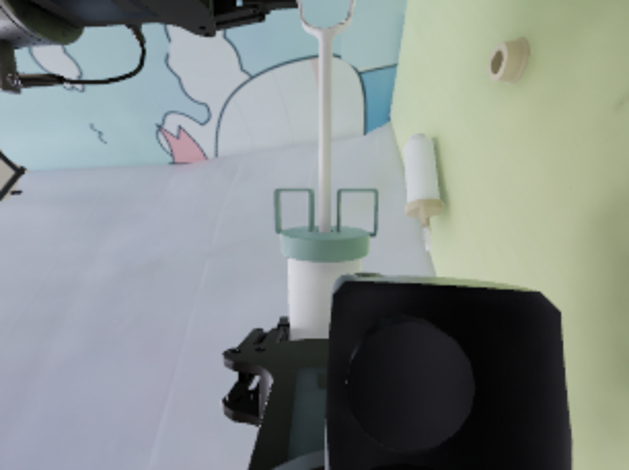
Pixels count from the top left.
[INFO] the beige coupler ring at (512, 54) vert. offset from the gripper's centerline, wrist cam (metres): up 0.21
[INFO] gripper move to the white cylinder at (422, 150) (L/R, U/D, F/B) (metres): right 0.15, up 0.19, forward 0.24
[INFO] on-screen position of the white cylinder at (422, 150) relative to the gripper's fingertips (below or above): above
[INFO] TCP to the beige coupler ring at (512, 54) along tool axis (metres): 0.04
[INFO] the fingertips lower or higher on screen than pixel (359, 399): higher
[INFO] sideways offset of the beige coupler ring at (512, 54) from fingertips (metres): right 0.15
